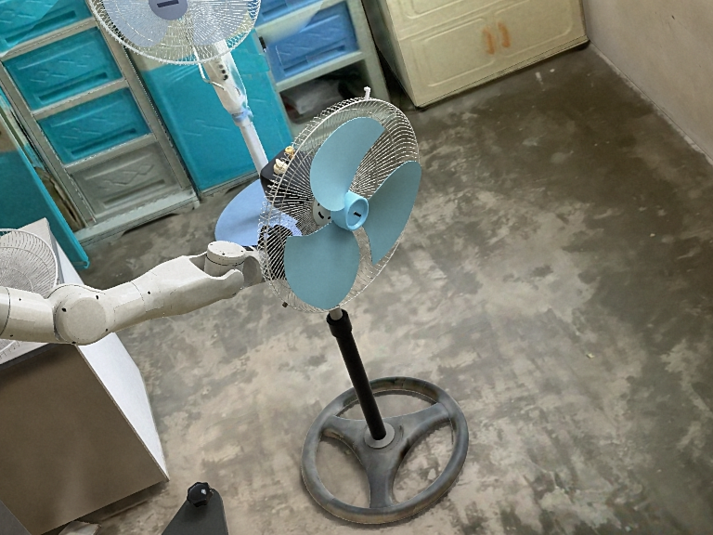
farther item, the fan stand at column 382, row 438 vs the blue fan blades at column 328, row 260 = fan stand
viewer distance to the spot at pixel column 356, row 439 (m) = 3.0
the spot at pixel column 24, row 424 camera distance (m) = 2.8
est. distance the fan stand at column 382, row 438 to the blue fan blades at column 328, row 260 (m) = 0.8
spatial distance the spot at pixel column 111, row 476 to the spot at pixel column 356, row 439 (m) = 0.6
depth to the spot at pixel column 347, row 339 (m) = 2.7
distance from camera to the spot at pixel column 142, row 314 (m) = 2.2
